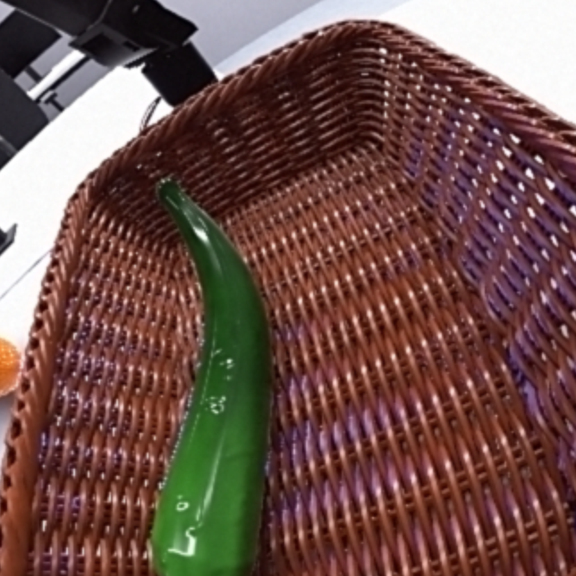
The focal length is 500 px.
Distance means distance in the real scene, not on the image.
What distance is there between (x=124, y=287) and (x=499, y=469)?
180 millimetres

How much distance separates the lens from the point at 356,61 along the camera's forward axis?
24.6cm

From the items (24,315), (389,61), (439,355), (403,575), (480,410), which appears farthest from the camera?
(24,315)

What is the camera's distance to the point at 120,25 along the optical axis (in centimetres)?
40.0

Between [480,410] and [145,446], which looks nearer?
[480,410]

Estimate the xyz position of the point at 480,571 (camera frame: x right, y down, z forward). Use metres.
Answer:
(0.052, 0.068, 0.109)

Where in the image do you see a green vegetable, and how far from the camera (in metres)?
(215, 505), 0.121 metres

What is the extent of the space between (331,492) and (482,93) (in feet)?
0.433

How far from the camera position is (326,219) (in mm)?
227

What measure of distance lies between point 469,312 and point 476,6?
32.2 centimetres

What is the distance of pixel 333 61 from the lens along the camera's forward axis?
0.824 feet

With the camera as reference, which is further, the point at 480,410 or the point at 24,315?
the point at 24,315

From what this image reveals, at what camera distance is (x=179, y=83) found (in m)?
0.475

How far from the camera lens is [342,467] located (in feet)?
0.469

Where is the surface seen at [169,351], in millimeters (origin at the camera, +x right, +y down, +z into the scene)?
(-52, 27, 214)

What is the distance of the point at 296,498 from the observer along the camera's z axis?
0.475 feet

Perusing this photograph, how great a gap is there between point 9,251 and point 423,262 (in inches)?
20.32

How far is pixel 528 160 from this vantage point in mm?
130
